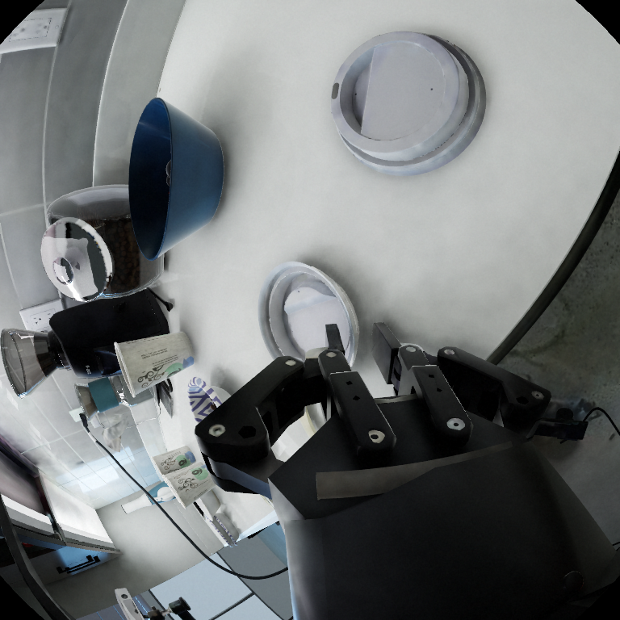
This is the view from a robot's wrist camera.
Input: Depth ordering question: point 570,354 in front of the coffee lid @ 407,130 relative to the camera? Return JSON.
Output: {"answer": false}
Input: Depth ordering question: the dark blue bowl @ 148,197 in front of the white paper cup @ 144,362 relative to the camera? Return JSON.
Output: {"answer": true}
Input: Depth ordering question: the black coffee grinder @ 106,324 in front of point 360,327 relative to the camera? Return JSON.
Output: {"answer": false}
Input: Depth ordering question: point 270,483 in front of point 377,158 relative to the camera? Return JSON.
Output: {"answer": true}
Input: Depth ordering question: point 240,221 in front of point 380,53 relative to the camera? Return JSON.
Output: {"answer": false}
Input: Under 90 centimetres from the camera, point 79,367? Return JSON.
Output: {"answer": true}
